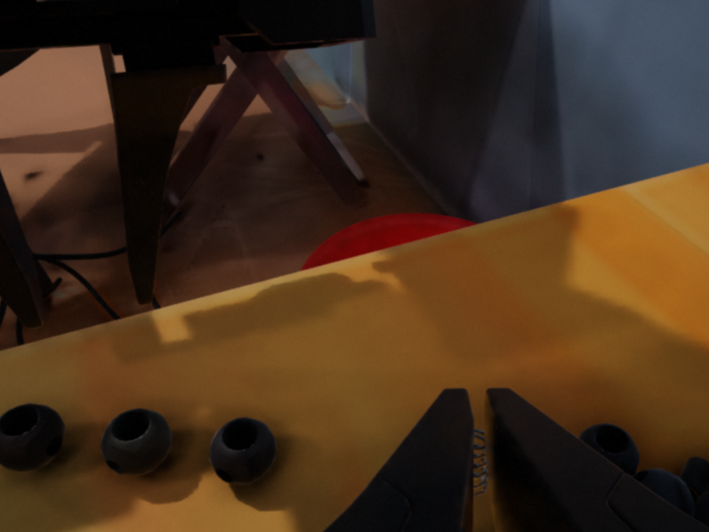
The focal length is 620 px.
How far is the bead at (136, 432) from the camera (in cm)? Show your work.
Physical size: about 1.8 cm
Edge pixels: (136, 408), (136, 475)
Size in the image = 475 - 408 = 67 px
Depth = focal length * physical size / size in the image = 620 * 1.8 / 67 = 16.7 cm
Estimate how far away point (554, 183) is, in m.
0.841
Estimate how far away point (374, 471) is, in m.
0.180
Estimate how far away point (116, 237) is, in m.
1.019
